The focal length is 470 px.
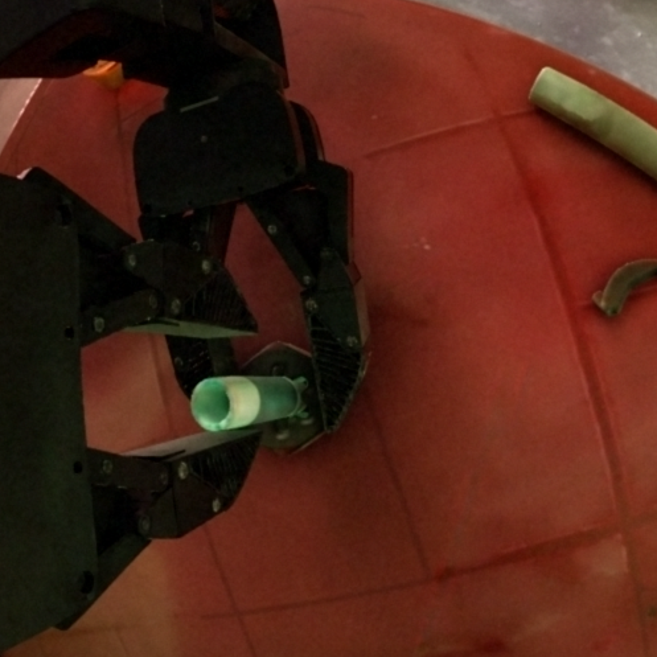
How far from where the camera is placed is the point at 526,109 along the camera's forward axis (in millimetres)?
243

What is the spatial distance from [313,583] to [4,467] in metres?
0.23

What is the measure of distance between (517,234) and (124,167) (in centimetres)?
27.0

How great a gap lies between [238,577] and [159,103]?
0.34 meters

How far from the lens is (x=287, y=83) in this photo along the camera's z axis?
0.24 meters

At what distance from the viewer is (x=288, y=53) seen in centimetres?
28.8

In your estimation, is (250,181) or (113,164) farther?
(113,164)

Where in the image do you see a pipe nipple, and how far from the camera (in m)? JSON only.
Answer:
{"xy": [224, 413], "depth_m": 0.191}

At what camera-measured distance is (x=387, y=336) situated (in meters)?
0.25

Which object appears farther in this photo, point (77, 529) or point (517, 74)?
point (517, 74)

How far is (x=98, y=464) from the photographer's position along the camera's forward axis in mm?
95

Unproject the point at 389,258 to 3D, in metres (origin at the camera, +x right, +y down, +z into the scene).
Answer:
(0.033, -0.039, 0.254)

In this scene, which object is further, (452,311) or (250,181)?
(452,311)

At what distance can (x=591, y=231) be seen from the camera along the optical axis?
227 mm

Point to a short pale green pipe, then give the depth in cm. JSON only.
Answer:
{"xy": [554, 97], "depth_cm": 21.9}

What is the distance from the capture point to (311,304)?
0.682ft

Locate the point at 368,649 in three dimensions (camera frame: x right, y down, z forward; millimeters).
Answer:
(21, 190, 232)

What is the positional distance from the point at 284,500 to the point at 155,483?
15.0 cm

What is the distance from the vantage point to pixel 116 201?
311 millimetres
